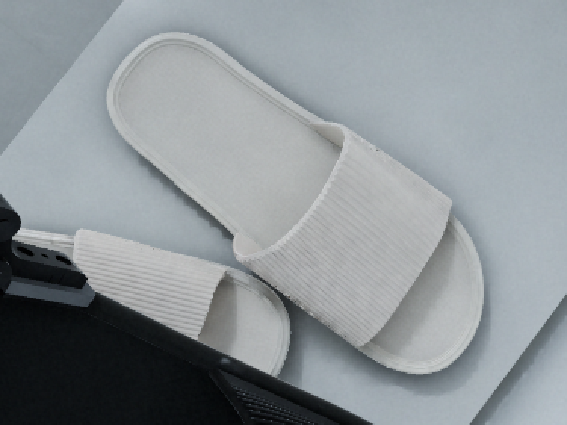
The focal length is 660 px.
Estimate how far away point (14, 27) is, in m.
1.300
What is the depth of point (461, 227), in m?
0.373
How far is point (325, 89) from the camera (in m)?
0.394
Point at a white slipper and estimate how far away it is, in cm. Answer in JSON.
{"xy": [362, 226], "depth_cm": 33.7}
